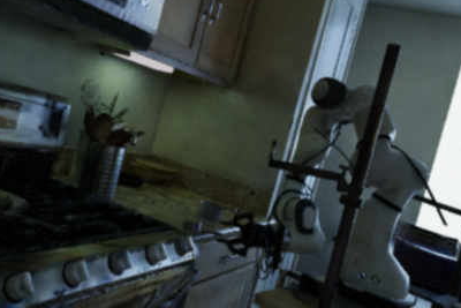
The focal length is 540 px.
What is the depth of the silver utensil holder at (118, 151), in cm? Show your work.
Real size ≈ 11.8 cm
Edges: (83, 164), (119, 173)
Size in the image = √((119 - 83)² + (173 - 164)²) = 37 px
Distance = focal length × real size / size in the image = 540 × 11.8 / 37 = 172.2 cm
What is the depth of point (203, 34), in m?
1.982
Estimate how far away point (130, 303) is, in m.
1.232
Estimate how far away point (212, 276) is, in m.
1.854
